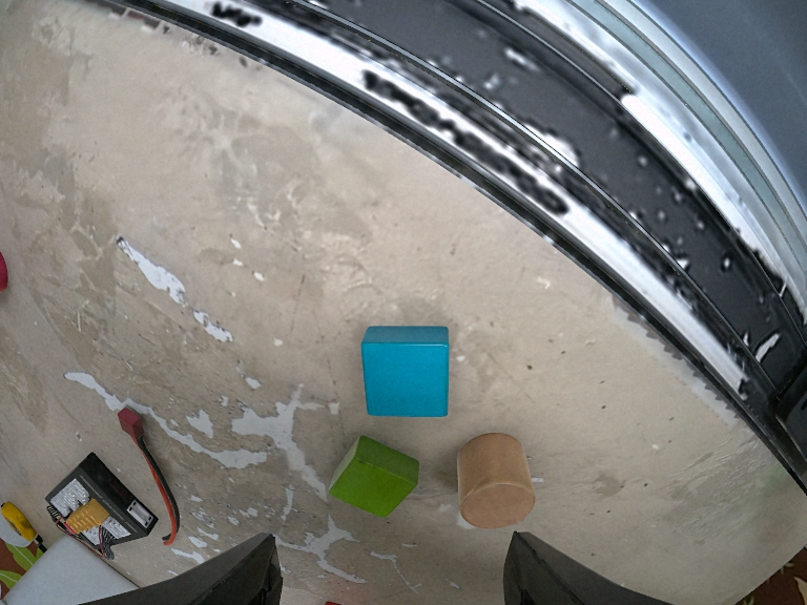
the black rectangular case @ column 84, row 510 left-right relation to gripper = left
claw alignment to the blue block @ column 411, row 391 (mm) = 5 right, then 18 up
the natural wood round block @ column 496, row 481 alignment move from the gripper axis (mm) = 35 right, then 14 down
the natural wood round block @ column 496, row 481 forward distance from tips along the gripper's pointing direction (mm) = 53
